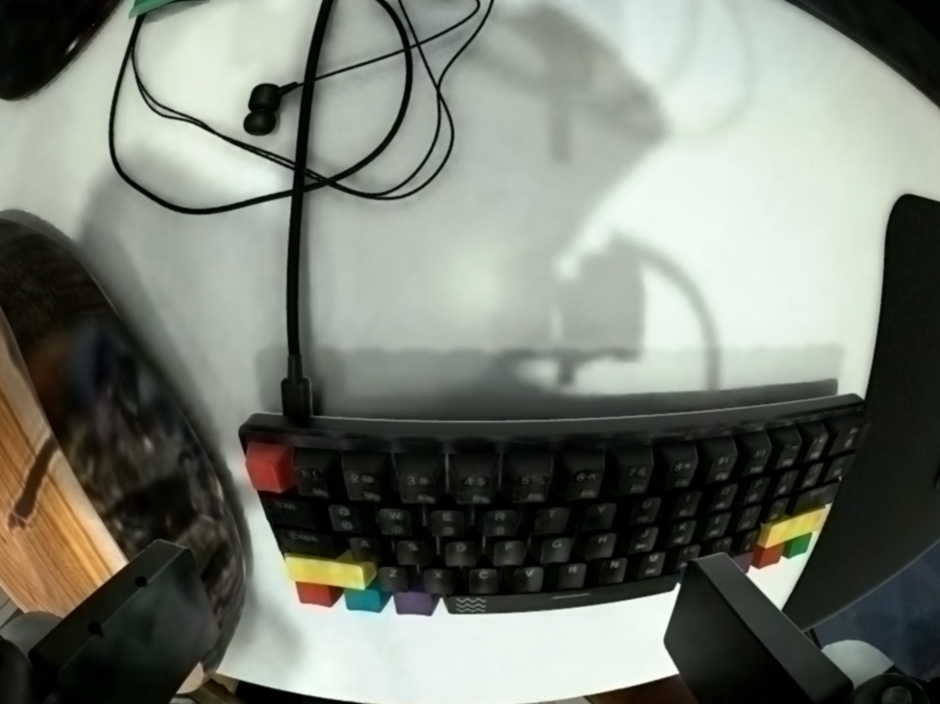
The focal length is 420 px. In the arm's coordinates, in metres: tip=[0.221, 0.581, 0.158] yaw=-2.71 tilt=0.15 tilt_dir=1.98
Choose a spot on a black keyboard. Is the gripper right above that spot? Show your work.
Black keyboard: at (429, 509)
Spot straight below the gripper: (452, 390)
Offset right in the picture ≈ -0.007 m
Offset up in the picture ≈ -0.033 m
Picture right, in the arm's axes = (cos(yaw), sin(yaw)) = (cos(-2.71), sin(-2.71)) = (-0.908, -0.418)
Picture up, in the arm's axes = (-sin(yaw), cos(yaw)) = (0.418, -0.908)
Move = offset right × picture right + offset up × picture up = -0.007 × (-0.908, -0.418) + (-0.033) × (0.418, -0.908) = (-0.007, 0.033) m
New position = tip + move = (0.221, 0.581) + (-0.007, 0.033) = (0.214, 0.614) m
Length of the move = √((-0.007)² + 0.033²) = 0.034 m
Lined up (within 0.02 m)? 0.034 ≥ 0.02, so no
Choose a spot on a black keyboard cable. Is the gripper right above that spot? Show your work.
Black keyboard cable: at (299, 399)
Spot straight below the gripper: (452, 390)
Offset right in the picture ≈ -0.056 m
Offset up in the picture ≈ 0.004 m
Picture right, in the arm's axes = (cos(yaw), sin(yaw)) = (cos(-2.71), sin(-2.71)) = (-0.908, -0.418)
Picture up, in the arm's axes = (-sin(yaw), cos(yaw)) = (0.418, -0.908)
Move = offset right × picture right + offset up × picture up = -0.056 × (-0.908, -0.418) + 0.004 × (0.418, -0.908) = (0.053, 0.020) m
New position = tip + move = (0.221, 0.581) + (0.053, 0.020) = (0.274, 0.601) m
Length of the move = √(0.053² + 0.020²) = 0.057 m
Lined up (within 0.02 m)? 0.057 ≥ 0.02, so no
